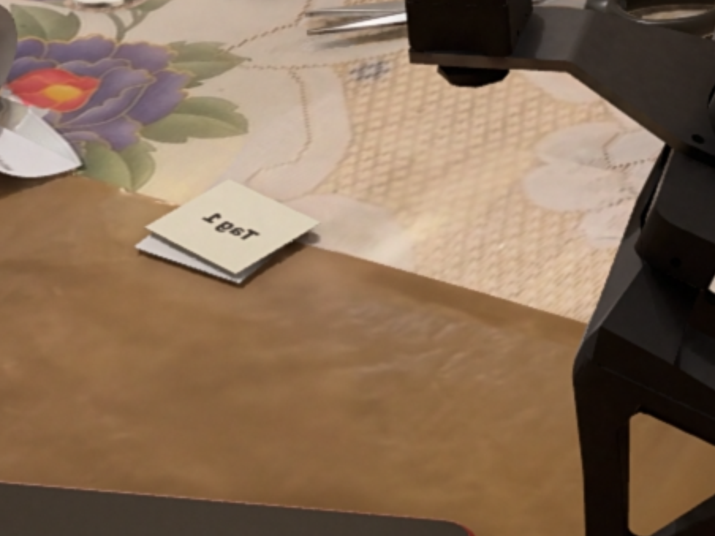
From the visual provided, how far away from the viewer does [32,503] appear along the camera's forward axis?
82.9cm

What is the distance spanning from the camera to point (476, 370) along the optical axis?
0.884 m

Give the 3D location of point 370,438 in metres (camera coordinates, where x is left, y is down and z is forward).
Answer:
(-0.004, 0.051, 0.860)

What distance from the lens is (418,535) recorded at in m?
0.802

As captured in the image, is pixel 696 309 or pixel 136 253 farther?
pixel 136 253

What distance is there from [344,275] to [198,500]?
0.135 meters

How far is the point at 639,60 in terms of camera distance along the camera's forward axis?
2.226 ft

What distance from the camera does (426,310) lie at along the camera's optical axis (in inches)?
35.99

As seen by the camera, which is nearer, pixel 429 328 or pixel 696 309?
pixel 696 309

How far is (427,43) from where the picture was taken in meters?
0.677

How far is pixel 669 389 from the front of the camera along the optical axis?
2.090 feet

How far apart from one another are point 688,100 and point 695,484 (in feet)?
0.612

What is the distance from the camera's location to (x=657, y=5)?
106.5cm

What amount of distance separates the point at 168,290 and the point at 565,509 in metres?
0.177

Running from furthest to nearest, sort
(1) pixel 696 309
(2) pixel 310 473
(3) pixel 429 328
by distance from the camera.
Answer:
1. (3) pixel 429 328
2. (2) pixel 310 473
3. (1) pixel 696 309

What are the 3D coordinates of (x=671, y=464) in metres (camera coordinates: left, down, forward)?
(-0.091, 0.057, 0.837)

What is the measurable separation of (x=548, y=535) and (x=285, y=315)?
0.468 feet

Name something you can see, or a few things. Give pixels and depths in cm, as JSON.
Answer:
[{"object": "cream printed label", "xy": [217, 225], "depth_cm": 95.9}]
